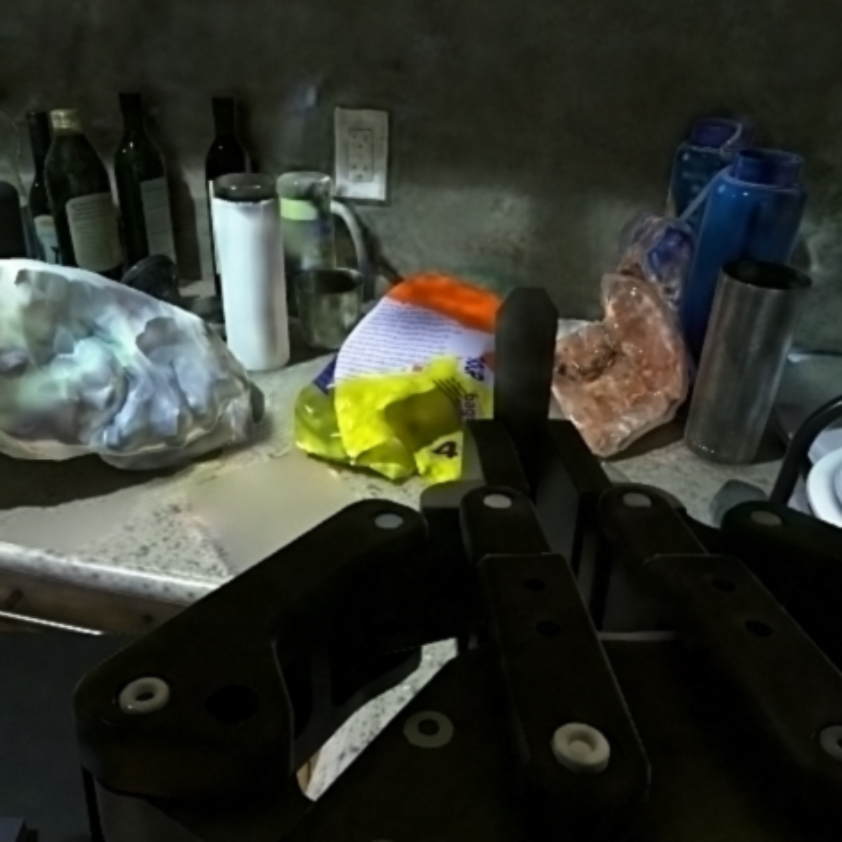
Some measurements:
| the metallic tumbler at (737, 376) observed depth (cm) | 72.1 |
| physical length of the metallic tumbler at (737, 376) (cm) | 19.7 |
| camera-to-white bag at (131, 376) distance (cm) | 70.0 |
